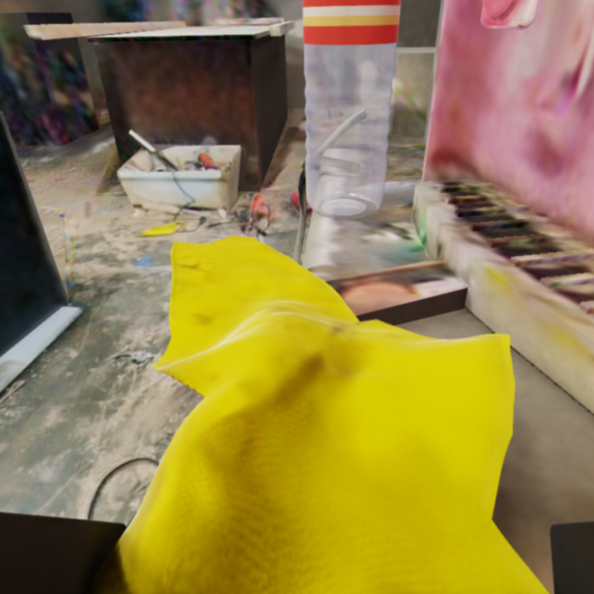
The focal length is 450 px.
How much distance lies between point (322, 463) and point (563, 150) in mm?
245

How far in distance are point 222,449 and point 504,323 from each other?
0.542 feet

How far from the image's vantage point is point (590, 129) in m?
0.225

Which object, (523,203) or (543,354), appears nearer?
(543,354)

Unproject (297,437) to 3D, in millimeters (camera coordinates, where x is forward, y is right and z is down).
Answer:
(82, 0, 26)

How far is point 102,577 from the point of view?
0.066 metres

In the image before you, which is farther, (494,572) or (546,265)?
(546,265)

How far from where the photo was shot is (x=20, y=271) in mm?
1335

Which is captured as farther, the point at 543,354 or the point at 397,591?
the point at 543,354

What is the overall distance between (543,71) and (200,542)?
0.959ft

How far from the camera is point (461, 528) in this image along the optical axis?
2.95 inches

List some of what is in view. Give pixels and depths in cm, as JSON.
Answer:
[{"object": "empty plastic bottle", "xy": [369, 13], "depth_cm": 25.9}]

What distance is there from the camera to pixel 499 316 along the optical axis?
20.3 cm

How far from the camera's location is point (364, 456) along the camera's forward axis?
0.270 ft

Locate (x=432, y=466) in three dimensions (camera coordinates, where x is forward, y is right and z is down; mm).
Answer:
(83, 25, 31)

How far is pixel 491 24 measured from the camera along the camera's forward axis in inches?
8.76

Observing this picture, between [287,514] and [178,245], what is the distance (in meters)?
0.136

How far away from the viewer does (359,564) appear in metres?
0.068
